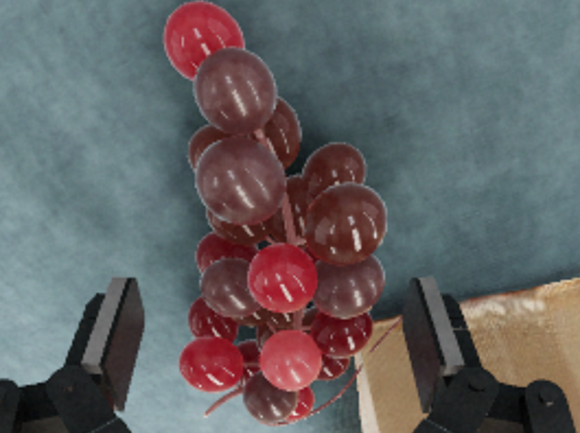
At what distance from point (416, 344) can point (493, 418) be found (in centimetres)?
3.6

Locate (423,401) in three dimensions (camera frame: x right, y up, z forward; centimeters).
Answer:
(3.8, -5.2, 13.0)

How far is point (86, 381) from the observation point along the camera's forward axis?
0.359 ft

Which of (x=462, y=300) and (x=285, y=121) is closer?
(x=285, y=121)

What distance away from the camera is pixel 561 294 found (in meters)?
0.204

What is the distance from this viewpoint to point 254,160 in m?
0.103

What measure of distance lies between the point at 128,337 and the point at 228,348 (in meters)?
0.034

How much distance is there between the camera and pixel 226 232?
5.59 inches

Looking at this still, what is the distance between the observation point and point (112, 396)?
4.85 inches

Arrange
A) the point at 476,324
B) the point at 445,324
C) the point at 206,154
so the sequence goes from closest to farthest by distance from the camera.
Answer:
the point at 206,154 → the point at 445,324 → the point at 476,324

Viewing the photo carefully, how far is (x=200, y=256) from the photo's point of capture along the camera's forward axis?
15.5cm

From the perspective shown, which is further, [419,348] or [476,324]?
[476,324]

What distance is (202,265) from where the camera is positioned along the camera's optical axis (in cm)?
15.5

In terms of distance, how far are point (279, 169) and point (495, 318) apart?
14.0 centimetres

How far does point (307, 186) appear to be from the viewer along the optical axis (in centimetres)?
14.0

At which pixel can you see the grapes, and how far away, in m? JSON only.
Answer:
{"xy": [333, 252], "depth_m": 0.114}

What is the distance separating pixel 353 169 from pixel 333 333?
0.157ft

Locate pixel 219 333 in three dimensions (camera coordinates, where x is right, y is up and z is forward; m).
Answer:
(-0.025, -0.043, 0.175)
